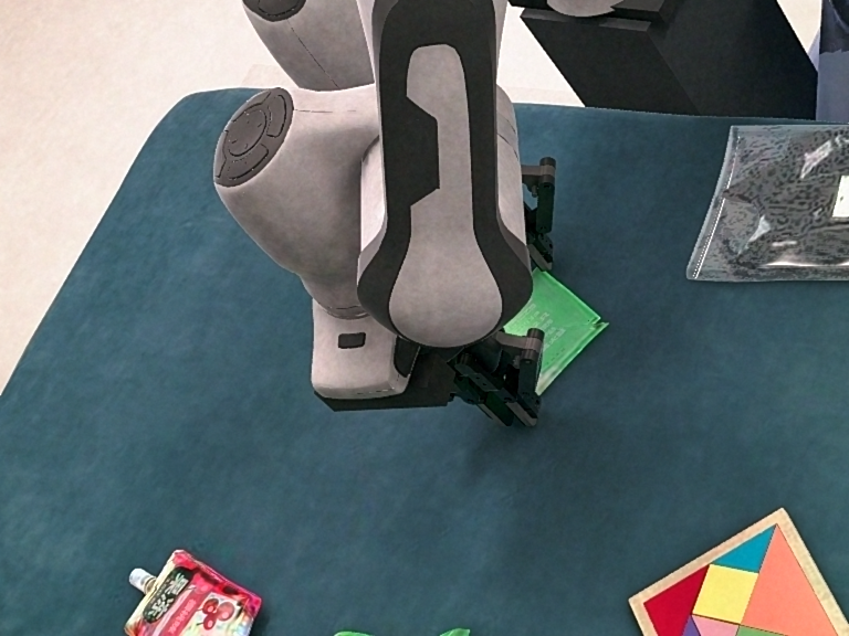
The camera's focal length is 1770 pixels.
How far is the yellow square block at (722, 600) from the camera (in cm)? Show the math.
Physical size ≈ 3.6 cm
Endpoints: (715, 620), (734, 568)
Size in the image = √((734 − 715)² + (620 − 568)²) = 55 px
Distance = focal length × physical size / size in the image = 1770 × 3.6 / 55 = 115.9 cm
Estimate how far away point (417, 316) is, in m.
0.990
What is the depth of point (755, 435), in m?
1.187
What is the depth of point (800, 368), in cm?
119.8
